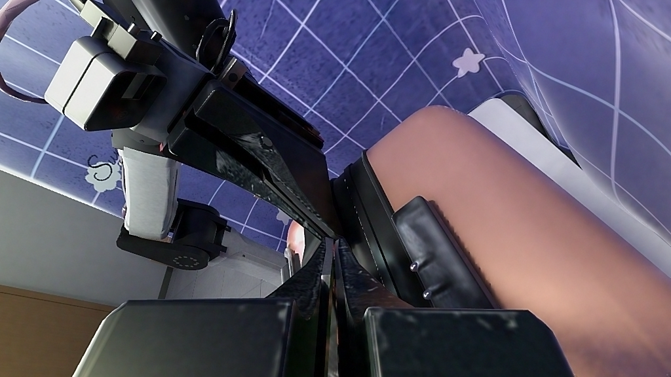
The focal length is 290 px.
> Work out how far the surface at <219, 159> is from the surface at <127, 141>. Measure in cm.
16.1 cm
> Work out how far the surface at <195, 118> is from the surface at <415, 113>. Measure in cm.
16.8 cm
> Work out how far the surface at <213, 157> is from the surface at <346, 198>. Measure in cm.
10.7 cm
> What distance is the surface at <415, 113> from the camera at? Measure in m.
0.245 m
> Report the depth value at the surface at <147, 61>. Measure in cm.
16.0 cm
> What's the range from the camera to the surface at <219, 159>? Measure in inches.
7.5 in
